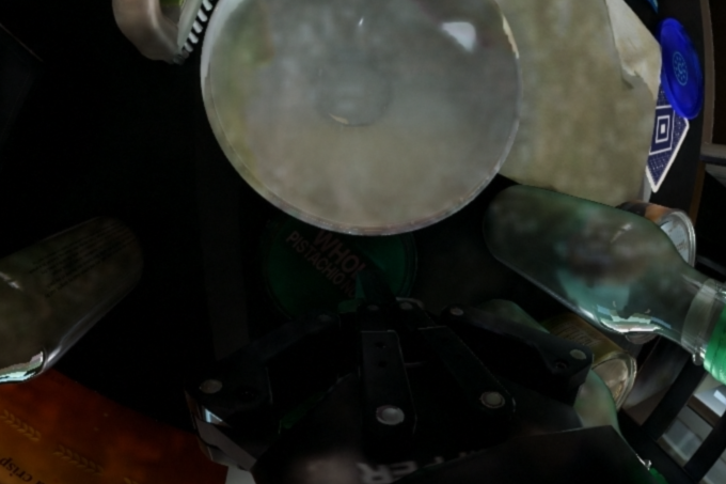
- the bowl at (380, 36) in-plane gripper correction (cm; count right and down as positive): +0.5, -12.2
- three-part end effector move to point (511, 13) (cm; positive means right and down and forward): +8.7, -15.2, +1.8
- nearer jaws point (69, 88) vs point (164, 253): point (164, 253)
- gripper approach distance the bowl at (380, 36) (cm): 0.8
